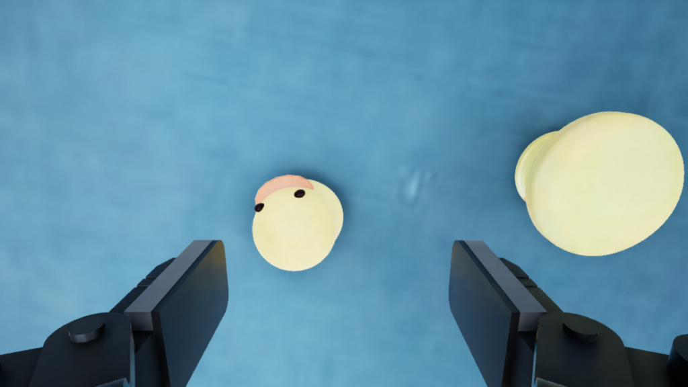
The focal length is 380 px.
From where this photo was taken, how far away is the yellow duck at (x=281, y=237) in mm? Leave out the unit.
125
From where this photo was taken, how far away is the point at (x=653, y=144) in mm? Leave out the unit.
120
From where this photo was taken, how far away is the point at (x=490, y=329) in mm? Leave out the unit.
80
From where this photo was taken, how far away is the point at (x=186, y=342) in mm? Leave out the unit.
82
